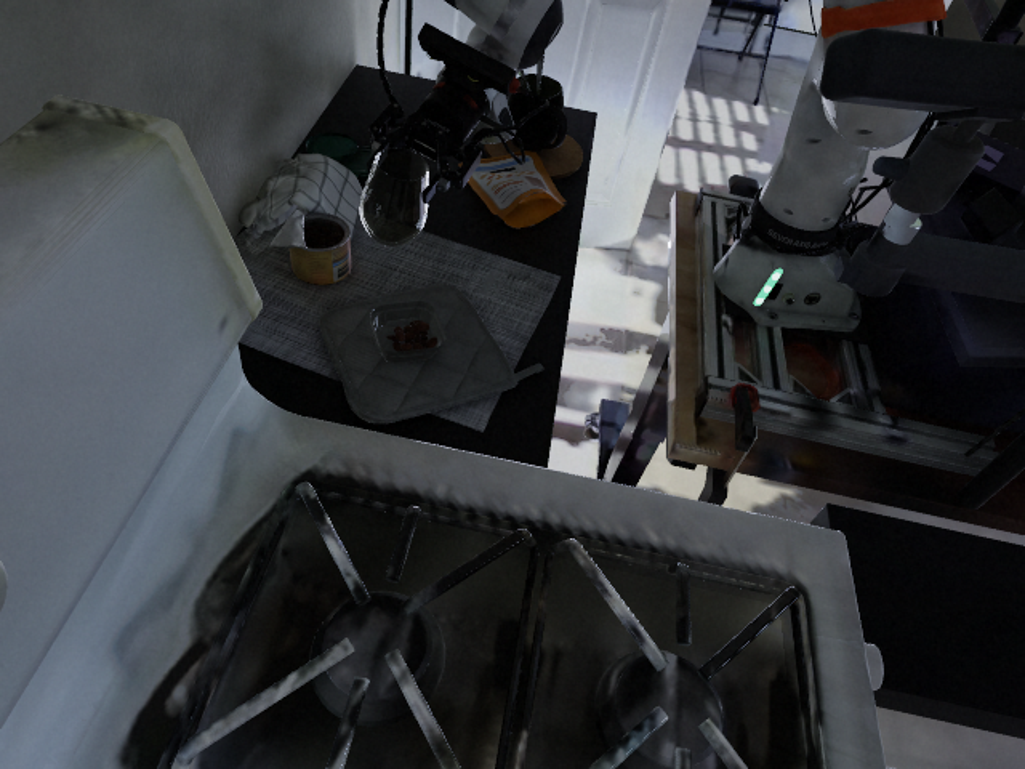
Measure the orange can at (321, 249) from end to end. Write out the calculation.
Actual size ≈ 11.0 cm
Edges: (288, 216), (347, 275)
Apparent size = √((347 - 288)² + (275 - 216)²) = 83 px
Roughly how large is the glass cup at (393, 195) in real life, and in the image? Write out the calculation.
Actual size ≈ 12.8 cm
Edges: (391, 246), (395, 147)
Apparent size = √((395 - 391)² + (246 - 147)²) = 99 px
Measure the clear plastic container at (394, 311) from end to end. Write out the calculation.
Actual size ≈ 9.5 cm
Edges: (373, 336), (443, 326)
Apparent size = √((443 - 373)² + (336 - 326)²) = 71 px
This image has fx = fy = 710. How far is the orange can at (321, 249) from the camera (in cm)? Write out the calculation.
Depth = focal length · actual size / apparent size = 710 · 11.0 / 83 = 94.1 cm
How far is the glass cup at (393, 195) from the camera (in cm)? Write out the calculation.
Depth = focal length · actual size / apparent size = 710 · 12.8 / 99 = 91.8 cm
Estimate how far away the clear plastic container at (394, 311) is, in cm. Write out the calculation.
Depth = focal length · actual size / apparent size = 710 · 9.5 / 71 = 95.0 cm
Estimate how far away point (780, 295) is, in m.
1.011
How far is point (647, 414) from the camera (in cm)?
124.6
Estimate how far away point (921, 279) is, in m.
0.437
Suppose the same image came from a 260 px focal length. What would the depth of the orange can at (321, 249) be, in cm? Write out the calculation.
Depth = focal length · actual size / apparent size = 260 · 11.0 / 83 = 34.5 cm
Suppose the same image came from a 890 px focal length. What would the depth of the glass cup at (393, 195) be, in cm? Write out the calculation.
Depth = focal length · actual size / apparent size = 890 · 12.8 / 99 = 115.1 cm
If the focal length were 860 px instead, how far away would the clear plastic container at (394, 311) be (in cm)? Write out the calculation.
Depth = focal length · actual size / apparent size = 860 · 9.5 / 71 = 115.1 cm
